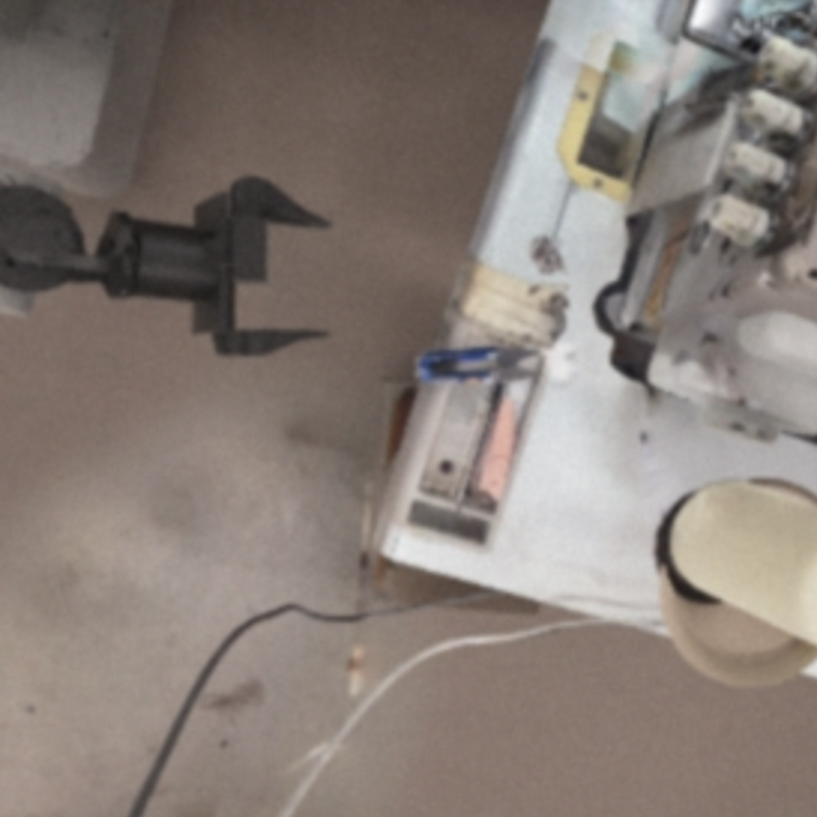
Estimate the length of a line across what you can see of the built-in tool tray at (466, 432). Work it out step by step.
True size ~ 18.8 cm
Opposite edges: (431, 541), (501, 329)
Size in the image = sqrt((501 - 431)**2 + (541 - 329)**2) = 223 px
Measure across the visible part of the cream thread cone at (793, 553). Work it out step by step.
True size ~ 5.9 cm
Opposite edges: (770, 622), (811, 504)
Size in the image = sqrt((811 - 770)**2 + (622 - 504)**2) = 125 px
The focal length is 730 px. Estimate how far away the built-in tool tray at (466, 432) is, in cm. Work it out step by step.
Distance = focal length * true size / size in the image = 730 * 18.8 / 223 = 61.5 cm
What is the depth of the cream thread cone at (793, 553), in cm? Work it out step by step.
Distance = focal length * true size / size in the image = 730 * 5.9 / 125 = 34.5 cm
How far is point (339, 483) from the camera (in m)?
1.350
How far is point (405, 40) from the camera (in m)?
1.319
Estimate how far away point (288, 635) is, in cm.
135.1
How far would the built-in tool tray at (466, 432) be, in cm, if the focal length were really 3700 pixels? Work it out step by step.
Distance = focal length * true size / size in the image = 3700 * 18.8 / 223 = 311.9 cm
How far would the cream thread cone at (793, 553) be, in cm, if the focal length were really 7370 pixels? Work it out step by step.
Distance = focal length * true size / size in the image = 7370 * 5.9 / 125 = 347.9 cm
